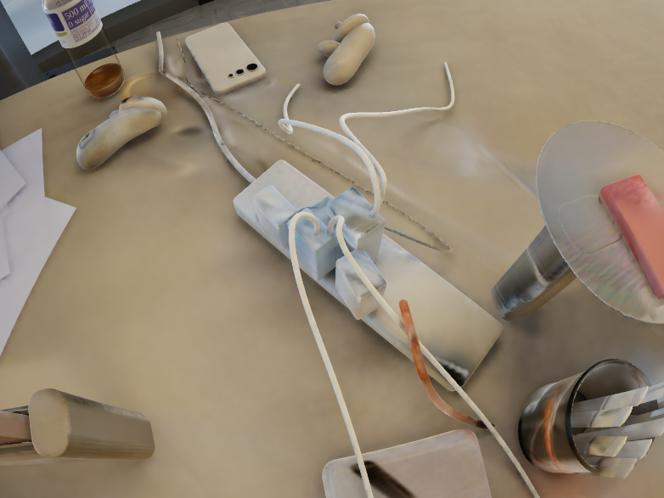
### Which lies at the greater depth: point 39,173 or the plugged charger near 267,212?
point 39,173

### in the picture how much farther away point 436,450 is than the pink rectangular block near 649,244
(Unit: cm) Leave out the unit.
5.4

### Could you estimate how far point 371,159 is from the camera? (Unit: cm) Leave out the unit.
29.6

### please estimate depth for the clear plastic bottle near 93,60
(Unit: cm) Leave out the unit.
46.0

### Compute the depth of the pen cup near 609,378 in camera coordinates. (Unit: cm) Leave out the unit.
29.3

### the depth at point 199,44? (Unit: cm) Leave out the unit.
55.6

